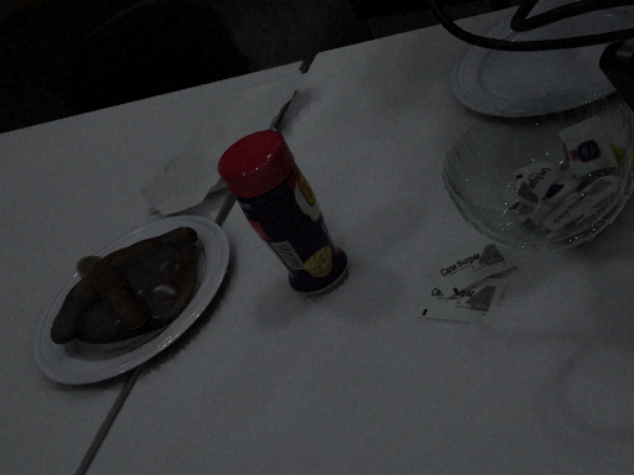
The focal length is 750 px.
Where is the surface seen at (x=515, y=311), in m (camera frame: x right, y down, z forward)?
(0.124, 0.046, 0.468)

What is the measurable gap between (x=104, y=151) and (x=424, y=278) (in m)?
0.53

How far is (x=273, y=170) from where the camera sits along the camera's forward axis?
1.603ft

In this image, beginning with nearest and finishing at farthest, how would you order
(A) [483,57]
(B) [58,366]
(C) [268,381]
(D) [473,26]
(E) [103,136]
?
(C) [268,381], (B) [58,366], (A) [483,57], (D) [473,26], (E) [103,136]

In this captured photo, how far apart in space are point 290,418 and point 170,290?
174mm

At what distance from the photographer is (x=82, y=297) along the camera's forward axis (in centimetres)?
61.0

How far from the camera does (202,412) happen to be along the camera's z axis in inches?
20.36

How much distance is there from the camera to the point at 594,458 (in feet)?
1.24

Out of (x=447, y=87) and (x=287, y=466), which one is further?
(x=447, y=87)

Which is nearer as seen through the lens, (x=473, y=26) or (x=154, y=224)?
(x=154, y=224)

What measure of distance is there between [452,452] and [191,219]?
14.16 inches

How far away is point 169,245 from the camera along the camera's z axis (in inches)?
24.99

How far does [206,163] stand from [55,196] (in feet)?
0.73

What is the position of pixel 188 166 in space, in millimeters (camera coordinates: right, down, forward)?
(-132, -73, 773)

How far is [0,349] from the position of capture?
684 millimetres

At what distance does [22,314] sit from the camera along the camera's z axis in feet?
2.34

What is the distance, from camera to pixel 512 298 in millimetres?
477
